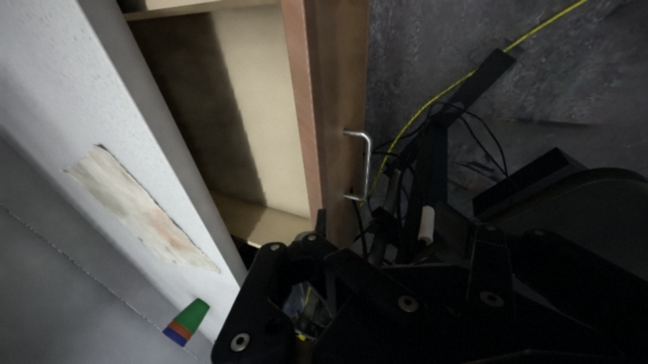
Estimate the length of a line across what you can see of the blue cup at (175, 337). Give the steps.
Real size ≈ 7.3 cm
Opposite edges: (164, 328), (185, 344)
Size in the image = √((185 - 164)² + (344 - 328)²) = 26 px
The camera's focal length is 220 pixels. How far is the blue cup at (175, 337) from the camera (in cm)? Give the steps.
Depth = focal length · real size / size in the image = 220 · 7.3 / 26 = 61.8 cm
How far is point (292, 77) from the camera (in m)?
0.176
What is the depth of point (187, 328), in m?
0.628
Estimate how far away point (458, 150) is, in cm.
96.2
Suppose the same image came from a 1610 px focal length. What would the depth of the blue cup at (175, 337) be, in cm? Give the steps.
Depth = focal length · real size / size in the image = 1610 · 7.3 / 26 = 452.0 cm
